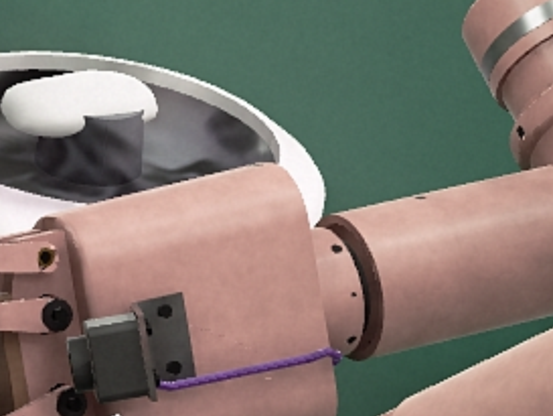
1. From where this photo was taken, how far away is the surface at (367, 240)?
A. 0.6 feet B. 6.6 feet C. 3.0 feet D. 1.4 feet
B
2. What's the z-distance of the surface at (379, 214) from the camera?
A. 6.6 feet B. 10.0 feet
A
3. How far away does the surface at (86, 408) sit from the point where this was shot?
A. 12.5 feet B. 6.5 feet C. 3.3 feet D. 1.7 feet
B
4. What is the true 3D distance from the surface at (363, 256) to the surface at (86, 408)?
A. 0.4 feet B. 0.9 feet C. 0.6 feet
A
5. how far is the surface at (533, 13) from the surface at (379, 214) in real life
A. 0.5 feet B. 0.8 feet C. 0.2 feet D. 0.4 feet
D
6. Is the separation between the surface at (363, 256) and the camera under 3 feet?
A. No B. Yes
A
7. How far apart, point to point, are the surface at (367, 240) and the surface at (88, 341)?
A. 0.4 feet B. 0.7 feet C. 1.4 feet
A
